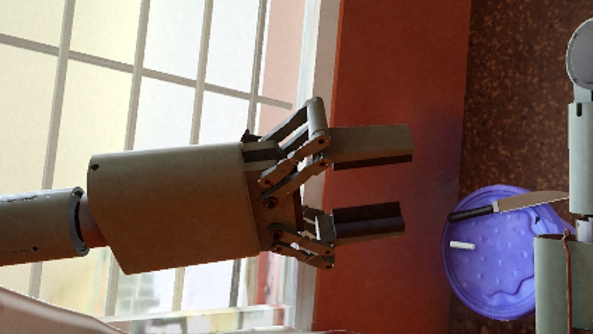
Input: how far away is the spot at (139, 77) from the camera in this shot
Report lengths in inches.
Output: 33.2 inches.
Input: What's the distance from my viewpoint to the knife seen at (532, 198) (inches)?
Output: 38.7 inches.
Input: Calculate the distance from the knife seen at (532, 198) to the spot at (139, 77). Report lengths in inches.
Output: 25.6 inches.
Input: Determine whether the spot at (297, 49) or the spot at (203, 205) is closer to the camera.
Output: The spot at (203, 205).
